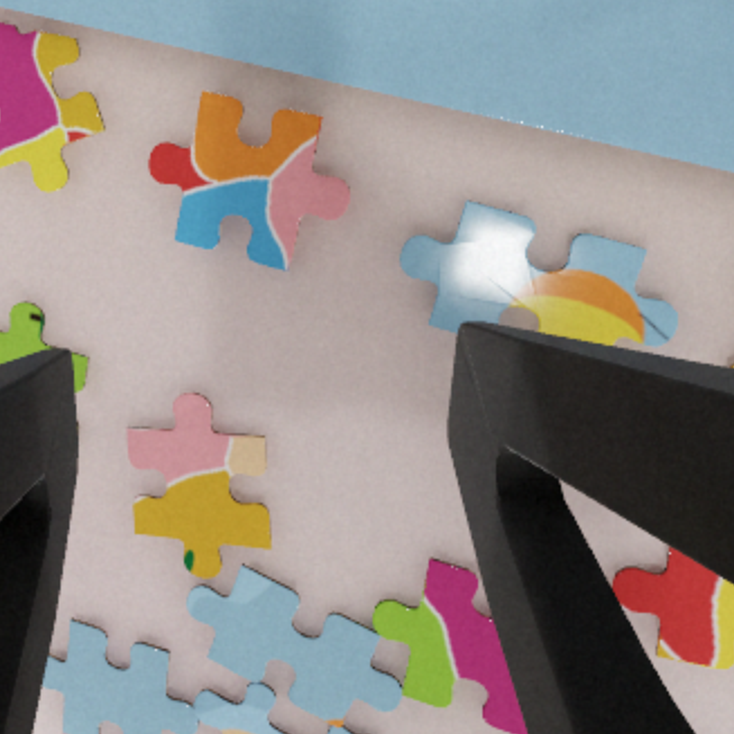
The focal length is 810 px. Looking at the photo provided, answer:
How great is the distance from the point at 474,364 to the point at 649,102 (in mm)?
62

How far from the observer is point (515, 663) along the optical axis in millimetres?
78

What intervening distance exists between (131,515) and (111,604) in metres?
0.021

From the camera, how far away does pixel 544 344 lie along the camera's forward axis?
6.7 centimetres

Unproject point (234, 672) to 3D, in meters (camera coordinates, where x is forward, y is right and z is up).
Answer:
(0.167, -0.027, -0.057)

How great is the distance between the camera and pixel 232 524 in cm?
15.7

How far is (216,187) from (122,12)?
3.4 cm

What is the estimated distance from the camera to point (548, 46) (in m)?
0.120

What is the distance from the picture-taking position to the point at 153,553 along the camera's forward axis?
0.164 metres

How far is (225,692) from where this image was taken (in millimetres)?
171

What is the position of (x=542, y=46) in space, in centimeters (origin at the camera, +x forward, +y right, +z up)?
(12.0, 2.6, 4.8)

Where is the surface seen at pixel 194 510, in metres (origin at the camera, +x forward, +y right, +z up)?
(0.157, -0.033, -0.026)

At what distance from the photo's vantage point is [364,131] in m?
0.132

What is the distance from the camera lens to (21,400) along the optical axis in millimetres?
61

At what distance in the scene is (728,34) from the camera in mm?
117
